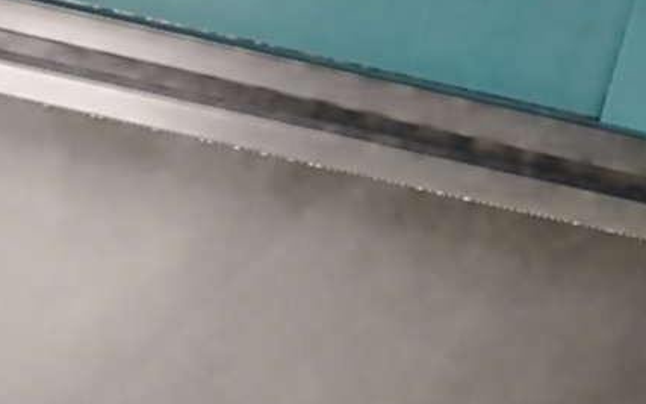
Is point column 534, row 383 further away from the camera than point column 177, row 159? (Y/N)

Y

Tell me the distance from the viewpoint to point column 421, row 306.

20.7 cm

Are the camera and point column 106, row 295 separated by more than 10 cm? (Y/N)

Y

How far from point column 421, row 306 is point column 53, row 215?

9.4 cm

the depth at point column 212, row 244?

19.6 cm

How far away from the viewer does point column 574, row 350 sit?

21.4 cm

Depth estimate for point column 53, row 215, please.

19.1 cm

